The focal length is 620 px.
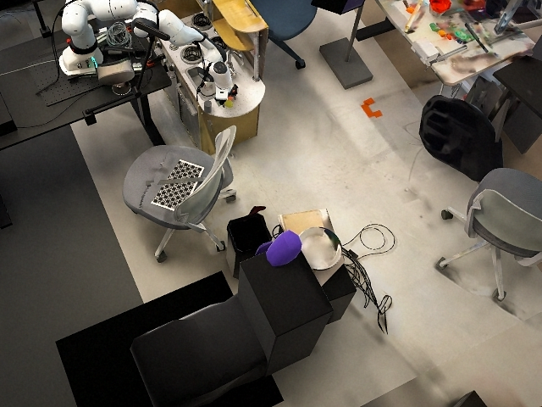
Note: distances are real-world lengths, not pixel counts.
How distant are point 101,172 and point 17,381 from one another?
1286 millimetres

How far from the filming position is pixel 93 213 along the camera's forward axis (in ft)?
11.971

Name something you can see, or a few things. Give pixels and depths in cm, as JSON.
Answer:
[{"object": "chair", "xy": [150, 164], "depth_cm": 334.3}]

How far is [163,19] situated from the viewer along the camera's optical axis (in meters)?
2.894

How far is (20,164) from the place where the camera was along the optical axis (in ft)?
12.346

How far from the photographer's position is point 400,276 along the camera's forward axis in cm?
360.3

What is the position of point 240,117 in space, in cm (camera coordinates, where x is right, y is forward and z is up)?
(-18.6, 369.9, 51.6)

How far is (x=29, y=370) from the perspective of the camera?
3.208 m

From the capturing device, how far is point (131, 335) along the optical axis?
3.329m

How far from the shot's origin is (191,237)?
11.881ft

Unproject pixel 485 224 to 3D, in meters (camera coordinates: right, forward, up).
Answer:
(1.135, 3.254, -0.110)

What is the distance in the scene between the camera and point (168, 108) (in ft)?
13.235

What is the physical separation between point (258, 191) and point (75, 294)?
1.224m

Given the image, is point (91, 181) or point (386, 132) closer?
point (91, 181)

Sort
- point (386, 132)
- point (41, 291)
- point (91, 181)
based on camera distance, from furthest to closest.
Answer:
point (386, 132), point (91, 181), point (41, 291)

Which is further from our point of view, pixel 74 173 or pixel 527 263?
pixel 74 173

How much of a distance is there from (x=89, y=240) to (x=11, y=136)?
790 millimetres

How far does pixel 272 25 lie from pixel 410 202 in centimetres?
139.2
